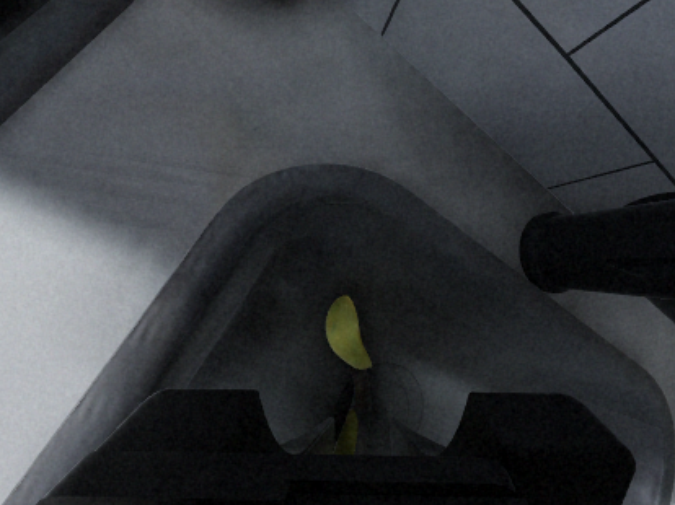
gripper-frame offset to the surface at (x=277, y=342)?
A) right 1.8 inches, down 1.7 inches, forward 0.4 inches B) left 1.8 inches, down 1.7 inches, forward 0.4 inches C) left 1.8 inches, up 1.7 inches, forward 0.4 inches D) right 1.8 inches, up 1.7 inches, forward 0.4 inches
C
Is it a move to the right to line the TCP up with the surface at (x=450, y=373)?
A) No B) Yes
B
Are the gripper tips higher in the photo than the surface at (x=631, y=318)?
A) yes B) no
B
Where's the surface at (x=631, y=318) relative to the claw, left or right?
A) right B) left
A
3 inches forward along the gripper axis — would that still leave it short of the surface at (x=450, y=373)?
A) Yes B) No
B
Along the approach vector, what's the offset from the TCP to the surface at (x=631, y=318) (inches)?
0.6 inches
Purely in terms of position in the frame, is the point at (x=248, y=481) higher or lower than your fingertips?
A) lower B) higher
A
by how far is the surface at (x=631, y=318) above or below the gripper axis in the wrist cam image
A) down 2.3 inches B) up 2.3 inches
B
